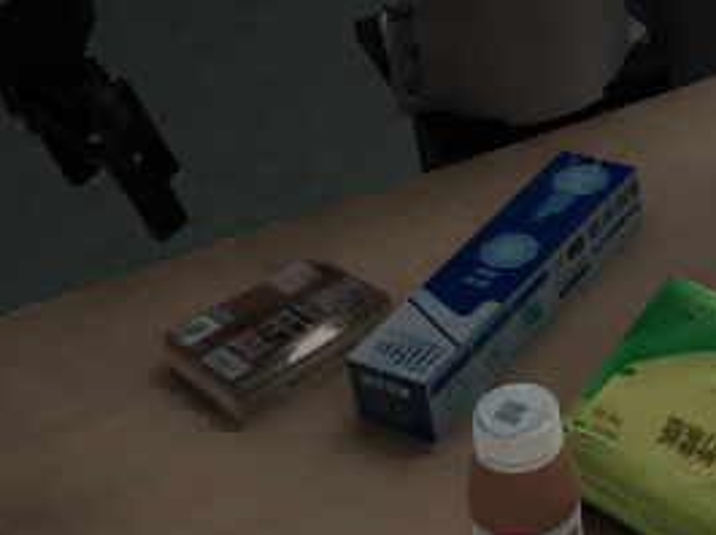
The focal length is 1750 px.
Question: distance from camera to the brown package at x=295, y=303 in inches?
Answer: 41.3

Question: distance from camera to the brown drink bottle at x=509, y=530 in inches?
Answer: 30.8

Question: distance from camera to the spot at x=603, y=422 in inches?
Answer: 34.2

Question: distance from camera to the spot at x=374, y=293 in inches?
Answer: 41.1

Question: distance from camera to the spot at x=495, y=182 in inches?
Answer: 45.8

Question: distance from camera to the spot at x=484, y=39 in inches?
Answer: 46.6

